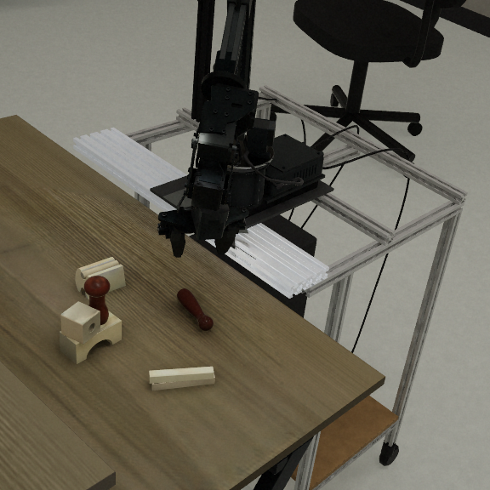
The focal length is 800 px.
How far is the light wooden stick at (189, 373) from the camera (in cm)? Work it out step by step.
True span ~ 6.9 cm
Endpoints: (148, 377), (213, 372)
Span in the image = sqrt((213 - 148)**2 + (377 - 372)**2) = 65 px
Depth = focal length * true span / span in the image = 800 * 6.9 / 65 = 84.9 cm
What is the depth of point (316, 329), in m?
1.007
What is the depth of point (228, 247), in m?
0.940
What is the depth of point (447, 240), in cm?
143.1
